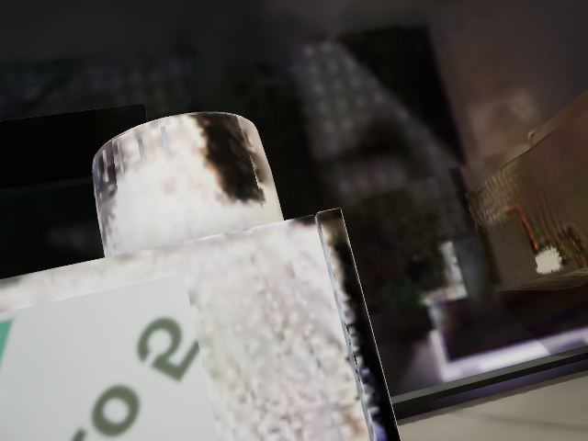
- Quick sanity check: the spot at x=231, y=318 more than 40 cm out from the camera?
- No
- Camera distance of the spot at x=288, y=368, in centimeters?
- Approx. 18 cm
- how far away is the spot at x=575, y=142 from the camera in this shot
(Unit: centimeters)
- Approx. 59 cm
